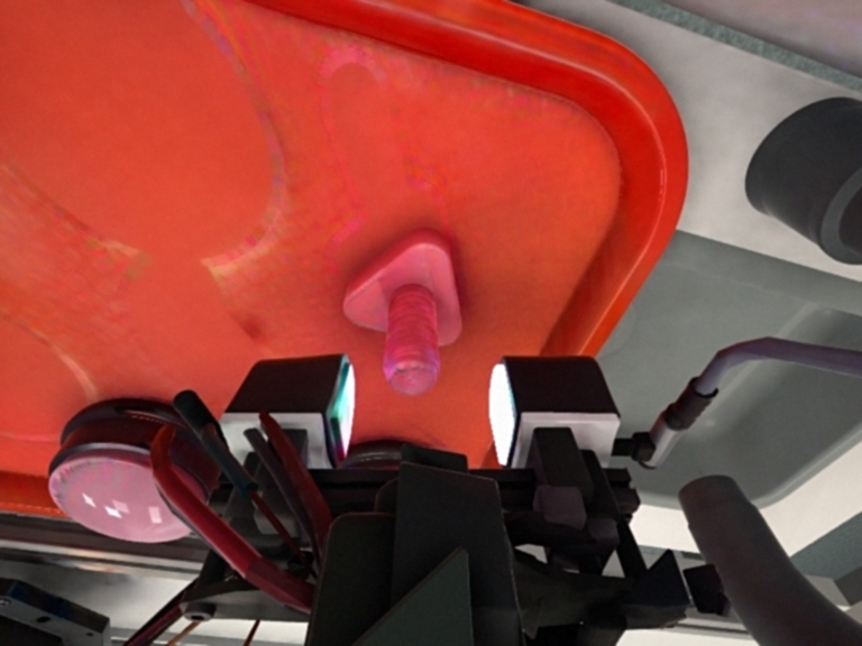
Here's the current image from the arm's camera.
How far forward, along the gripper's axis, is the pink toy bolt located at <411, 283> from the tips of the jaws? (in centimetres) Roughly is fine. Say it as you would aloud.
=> four centimetres
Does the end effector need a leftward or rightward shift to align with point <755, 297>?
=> right
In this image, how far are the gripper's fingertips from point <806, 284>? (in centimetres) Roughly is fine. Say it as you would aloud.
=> seventeen centimetres
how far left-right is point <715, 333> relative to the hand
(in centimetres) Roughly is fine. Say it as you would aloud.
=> right nineteen centimetres
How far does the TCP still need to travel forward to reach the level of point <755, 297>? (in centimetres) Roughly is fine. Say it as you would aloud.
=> twelve centimetres
